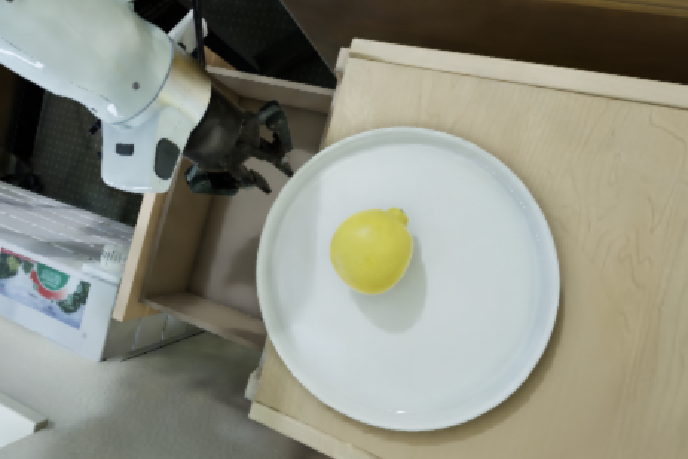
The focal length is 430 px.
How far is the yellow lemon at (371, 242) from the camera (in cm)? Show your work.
Physical span ≈ 6.9 cm
Edge pixels: (371, 209), (371, 293)
Apparent span = 293 - 209 = 84 px
Depth = focal length × physical span / apparent span = 430 × 6.9 / 84 = 35.3 cm
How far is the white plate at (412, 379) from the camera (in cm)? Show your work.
Physical span ≈ 26.8 cm
Edge pixels: (298, 169), (516, 387)
Apparent span = √((516 - 298)² + (387 - 169)²) = 308 px
Depth = focal length × physical span / apparent span = 430 × 26.8 / 308 = 37.4 cm
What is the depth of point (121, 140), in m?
0.35
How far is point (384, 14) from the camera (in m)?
0.52
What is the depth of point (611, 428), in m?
0.34
